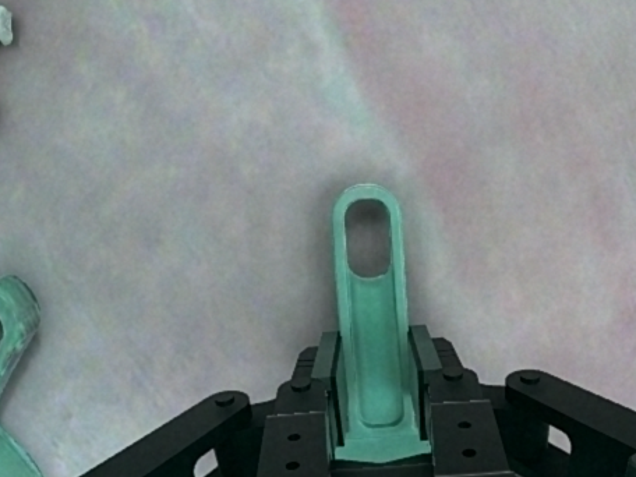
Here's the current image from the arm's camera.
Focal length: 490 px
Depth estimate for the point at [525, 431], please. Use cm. Approximately 10.0cm.
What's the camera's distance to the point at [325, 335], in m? The depth is 0.151m.
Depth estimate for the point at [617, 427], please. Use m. It's 0.077m away.
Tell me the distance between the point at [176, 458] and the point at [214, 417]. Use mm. About 16mm.
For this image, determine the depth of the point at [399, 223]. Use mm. I'd say 142mm.
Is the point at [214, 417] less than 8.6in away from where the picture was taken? Yep.
